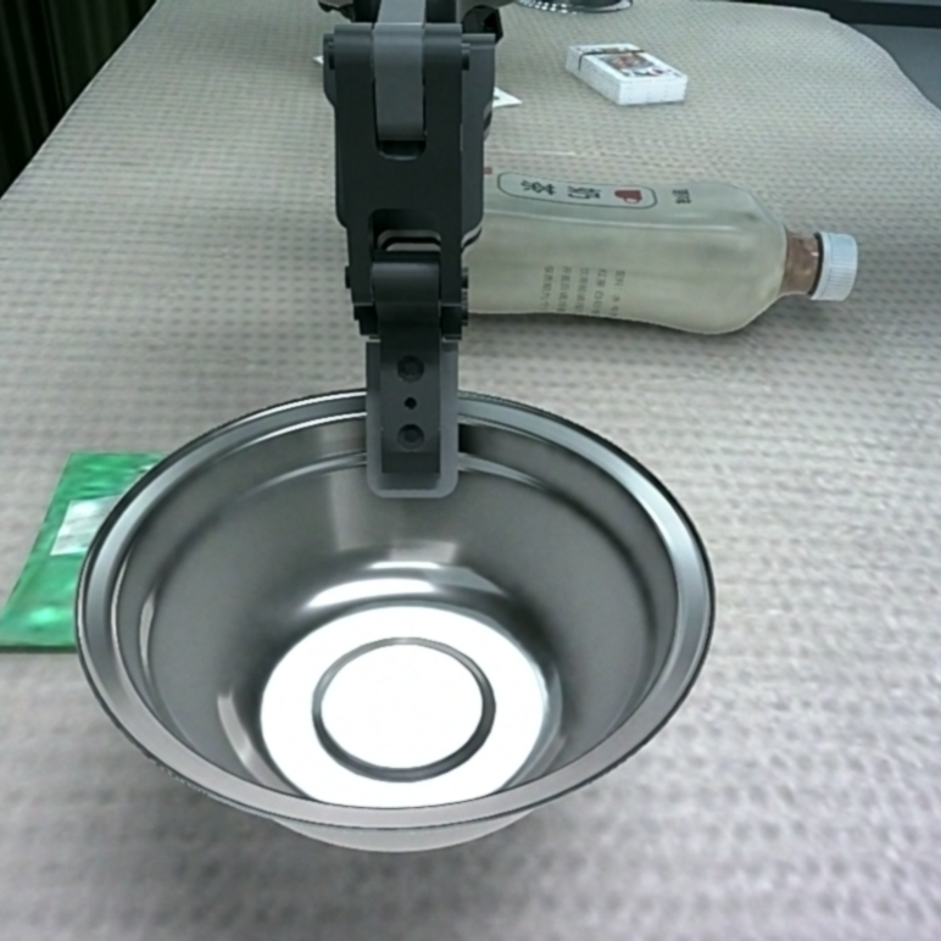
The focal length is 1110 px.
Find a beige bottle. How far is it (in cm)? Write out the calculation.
Location: (635, 265)
Opposite edges: (636, 320), (649, 184)
Span in pixels = sqrt((649 - 636)**2 + (320 - 184)**2) = 137 px
Actual span ~ 6.3 cm
Depth = focal length * actual span / span in pixels = 1110 * 6.3 / 137 = 51.0 cm
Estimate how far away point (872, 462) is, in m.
0.442
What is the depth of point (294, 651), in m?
0.269
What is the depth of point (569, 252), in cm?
48.9
